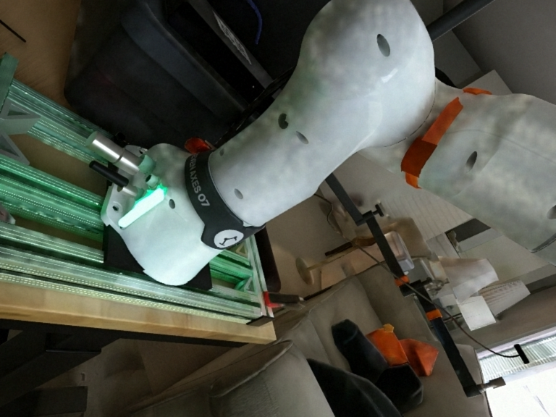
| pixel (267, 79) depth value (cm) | 60 |
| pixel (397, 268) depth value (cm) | 84 |
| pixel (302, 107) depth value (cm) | 30 |
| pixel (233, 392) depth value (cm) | 65 |
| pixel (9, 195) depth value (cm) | 33 |
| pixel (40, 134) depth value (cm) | 42 |
